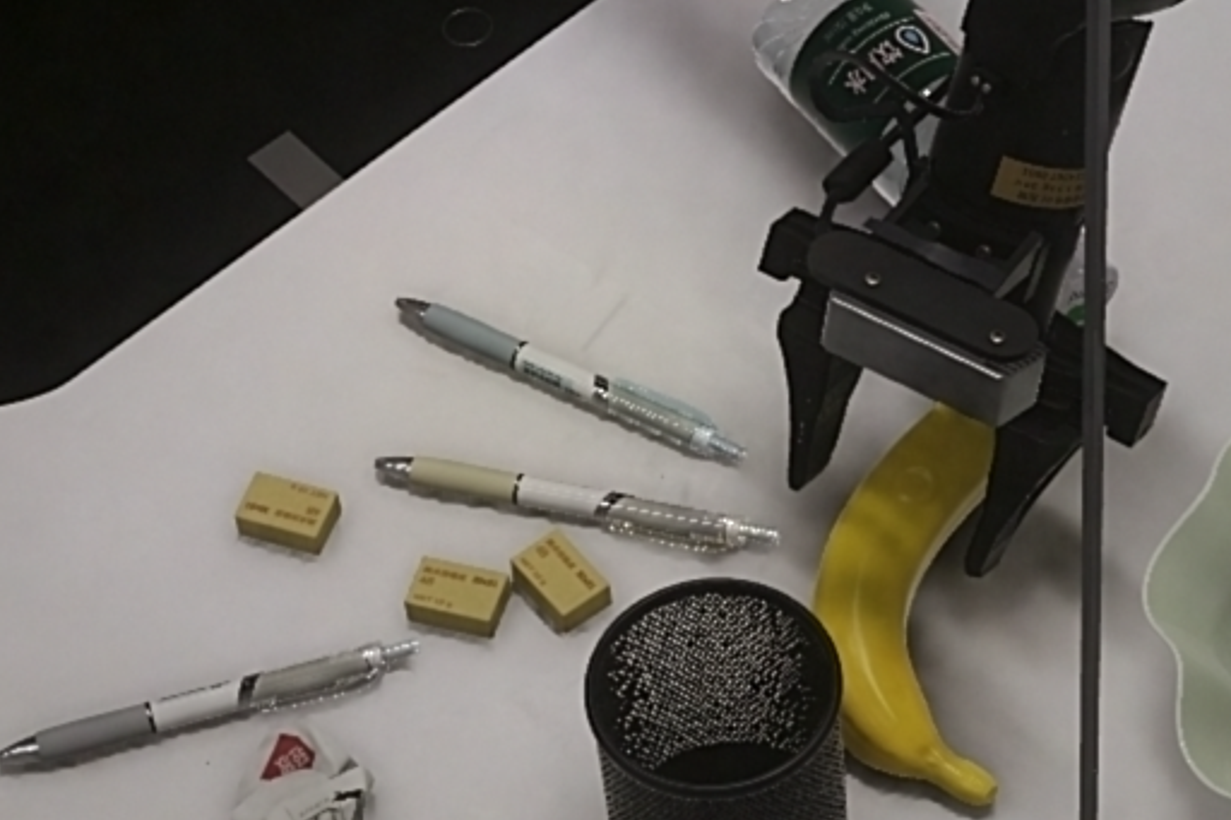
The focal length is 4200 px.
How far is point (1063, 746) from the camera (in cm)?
144.4
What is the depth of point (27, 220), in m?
1.65
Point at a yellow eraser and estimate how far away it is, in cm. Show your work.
Position in the image: (551, 566)
Edges: (529, 546), (593, 617)
Span in the image = √((593 − 529)² + (617 − 546)²) = 96 px
Actual span ≈ 3.4 cm
Distance from the camera = focal length × actual span ÷ span in the image = 4200 × 3.4 ÷ 96 = 148.8 cm
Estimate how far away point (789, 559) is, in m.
1.50
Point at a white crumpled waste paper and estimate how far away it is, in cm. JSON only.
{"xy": [299, 794], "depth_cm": 142.6}
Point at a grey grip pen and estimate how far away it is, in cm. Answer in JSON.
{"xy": [73, 741], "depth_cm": 145.3}
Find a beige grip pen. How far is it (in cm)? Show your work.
Position in the image: (585, 498)
Edges: (375, 468), (776, 543)
Span in the image = √((776 − 375)² + (543 − 468)²) = 408 px
Actual span ≈ 14.9 cm
Distance from the camera = focal length × actual span ÷ span in the image = 4200 × 14.9 ÷ 408 = 153.4 cm
